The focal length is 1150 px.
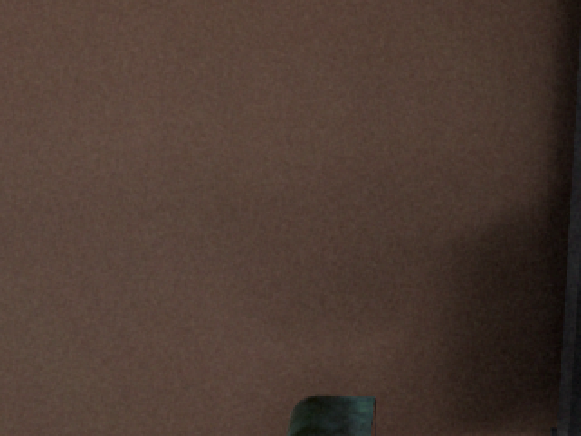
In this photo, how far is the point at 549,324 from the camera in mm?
106

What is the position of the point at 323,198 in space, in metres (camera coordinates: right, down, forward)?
(0.003, -0.002, 0.109)

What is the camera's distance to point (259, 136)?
10.9 cm

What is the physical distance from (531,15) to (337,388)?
0.041 metres

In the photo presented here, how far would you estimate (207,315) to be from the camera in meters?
0.117

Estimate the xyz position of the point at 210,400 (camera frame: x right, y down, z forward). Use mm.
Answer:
(-8, 19, 120)

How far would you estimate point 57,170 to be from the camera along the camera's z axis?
4.59 inches

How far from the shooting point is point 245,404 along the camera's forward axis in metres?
0.118

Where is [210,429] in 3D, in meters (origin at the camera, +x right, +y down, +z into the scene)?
(-0.008, 0.022, 0.121)

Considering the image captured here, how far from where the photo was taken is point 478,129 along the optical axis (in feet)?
0.335

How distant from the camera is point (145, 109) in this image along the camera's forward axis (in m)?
0.112

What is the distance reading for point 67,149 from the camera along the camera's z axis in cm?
11.5

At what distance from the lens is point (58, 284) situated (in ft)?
0.396
